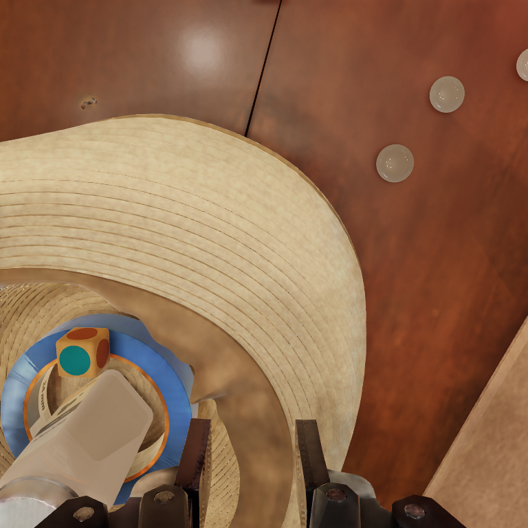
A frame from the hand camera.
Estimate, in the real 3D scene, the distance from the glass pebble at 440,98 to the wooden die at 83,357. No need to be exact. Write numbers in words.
twenty-three centimetres
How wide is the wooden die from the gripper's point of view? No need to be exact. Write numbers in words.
three centimetres
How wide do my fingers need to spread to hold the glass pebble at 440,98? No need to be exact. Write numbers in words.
two centimetres
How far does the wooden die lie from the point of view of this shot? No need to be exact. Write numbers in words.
twenty-six centimetres
